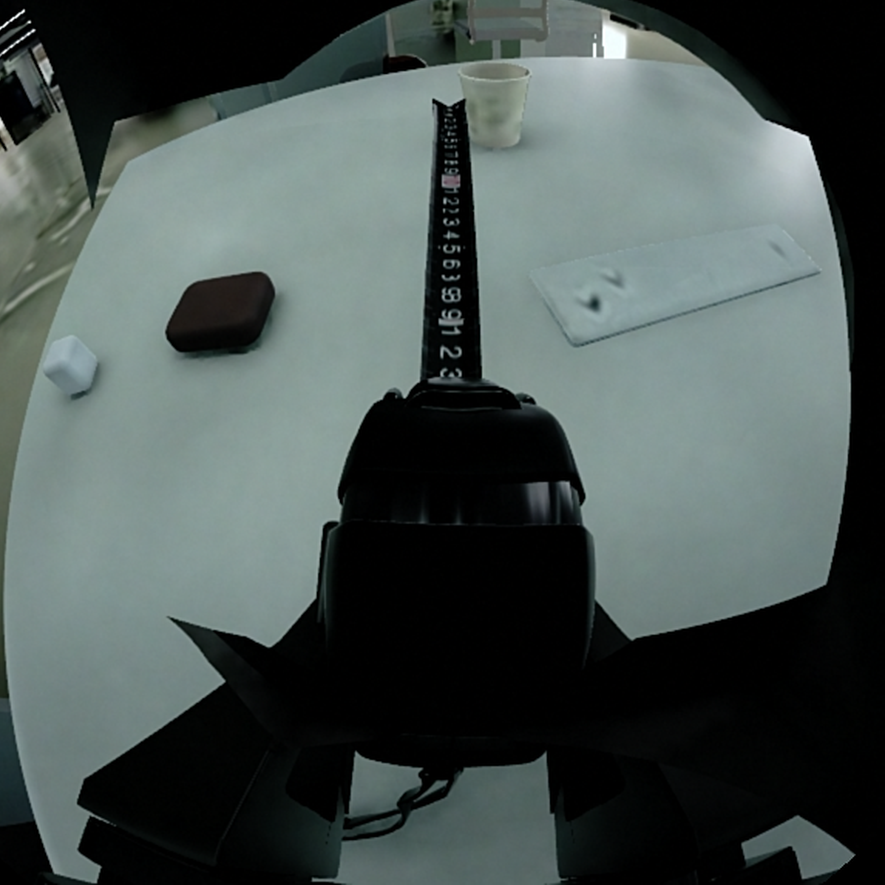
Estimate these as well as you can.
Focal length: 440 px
**Question:** Looking at the image, how far left or right of the fingertips is the white flat strip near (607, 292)? I need it in millimeters. Number only. Positive means left.
**Answer:** -110

**Question:** sideways and vertical correction to aim the gripper at the dark brown case near (220, 298)? I need it in millimeters. Number only. Use signs: + is left and up.
**Answer:** (+158, +19)

**Question:** how far do my fingers have to go to hit the white paper cup, each way
I need it in millimeters. Number only. Use signs: + is left and up and forward.
**Answer:** (-55, +167, +378)

**Question:** Estimate the straight-line distance from the gripper tips to the white rounded cube. I need it in millimeters. Number only.
**Answer:** 326

**Question:** After a 440 mm push forward along its pointing axis, is the end effector still shy of the white flat strip?
**Answer:** No

